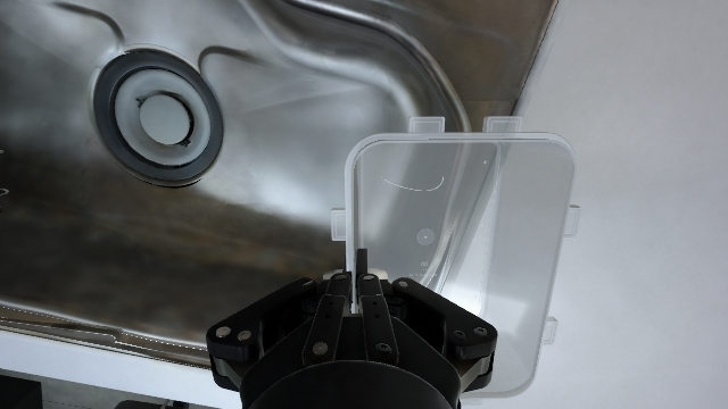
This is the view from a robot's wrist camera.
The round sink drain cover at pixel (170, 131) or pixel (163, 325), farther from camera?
The round sink drain cover at pixel (170, 131).
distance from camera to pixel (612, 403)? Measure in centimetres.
Roughly 37.6 centimetres.
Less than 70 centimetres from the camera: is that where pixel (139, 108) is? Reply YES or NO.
YES.
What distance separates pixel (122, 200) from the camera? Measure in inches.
Roughly 19.3 inches.
